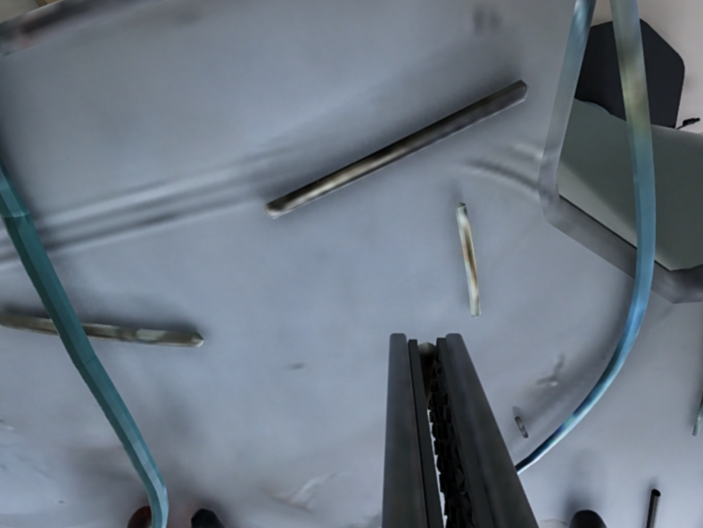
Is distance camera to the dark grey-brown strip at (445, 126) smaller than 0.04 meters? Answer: no
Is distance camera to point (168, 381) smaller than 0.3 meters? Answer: yes
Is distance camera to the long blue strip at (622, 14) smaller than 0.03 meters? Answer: no
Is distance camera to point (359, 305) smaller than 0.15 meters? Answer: yes
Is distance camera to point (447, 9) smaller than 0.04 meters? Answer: no
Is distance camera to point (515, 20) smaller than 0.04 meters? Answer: no
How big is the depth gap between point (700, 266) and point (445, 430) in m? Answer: 0.039 meters
